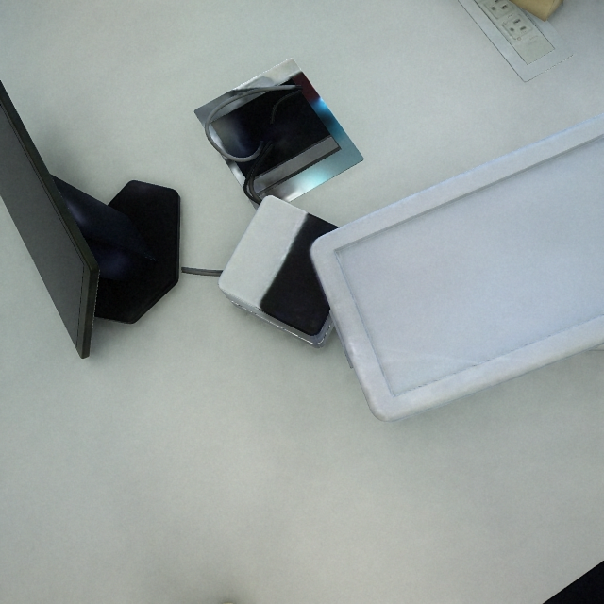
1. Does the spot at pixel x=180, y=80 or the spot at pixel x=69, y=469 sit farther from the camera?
The spot at pixel x=180, y=80
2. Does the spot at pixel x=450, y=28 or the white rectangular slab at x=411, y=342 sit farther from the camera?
The spot at pixel x=450, y=28
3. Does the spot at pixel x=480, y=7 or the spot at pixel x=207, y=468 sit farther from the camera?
The spot at pixel x=480, y=7
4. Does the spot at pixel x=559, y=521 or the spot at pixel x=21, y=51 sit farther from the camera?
The spot at pixel x=21, y=51
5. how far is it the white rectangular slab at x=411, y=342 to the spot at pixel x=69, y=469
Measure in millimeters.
396mm
